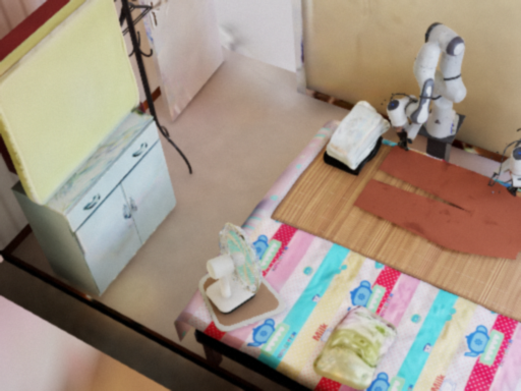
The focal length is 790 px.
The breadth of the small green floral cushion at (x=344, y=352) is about 0.9 ft.
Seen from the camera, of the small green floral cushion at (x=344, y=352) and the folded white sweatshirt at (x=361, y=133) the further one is the folded white sweatshirt.
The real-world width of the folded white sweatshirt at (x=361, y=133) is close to 0.7 ft.
